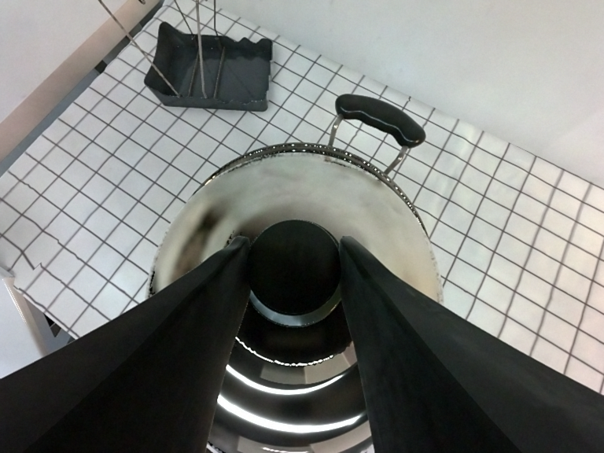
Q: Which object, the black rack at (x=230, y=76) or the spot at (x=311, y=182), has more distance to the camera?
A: That would be the black rack at (x=230, y=76).
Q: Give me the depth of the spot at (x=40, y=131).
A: Maybe 1079 mm.
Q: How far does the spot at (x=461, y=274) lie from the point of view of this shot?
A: 269 mm.
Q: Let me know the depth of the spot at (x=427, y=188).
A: About 296 mm from the camera.
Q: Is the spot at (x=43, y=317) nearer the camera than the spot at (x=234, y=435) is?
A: No.
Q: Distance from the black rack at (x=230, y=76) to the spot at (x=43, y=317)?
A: About 524 mm apart.
